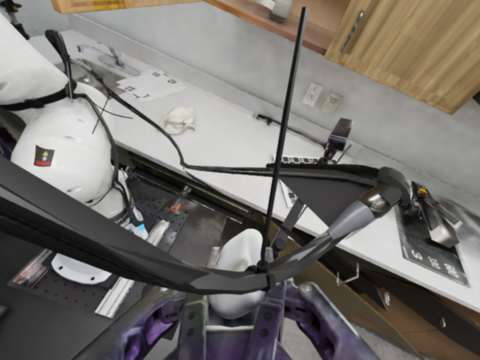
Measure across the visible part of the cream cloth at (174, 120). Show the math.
Real size ≈ 15.2 cm
Edge pixels: (161, 121), (194, 119)
Size in pixels = √((194 - 161)² + (121 - 119)²) = 33 px
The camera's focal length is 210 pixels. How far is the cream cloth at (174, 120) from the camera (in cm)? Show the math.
Depth = focal length × real size / size in pixels = 210 × 15.2 / 33 = 96.7 cm
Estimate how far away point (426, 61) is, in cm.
59.6
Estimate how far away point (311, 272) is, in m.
1.09
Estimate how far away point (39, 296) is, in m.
0.50
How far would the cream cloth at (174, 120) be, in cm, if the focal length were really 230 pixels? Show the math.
Depth = focal length × real size / size in pixels = 230 × 15.2 / 33 = 105.9 cm
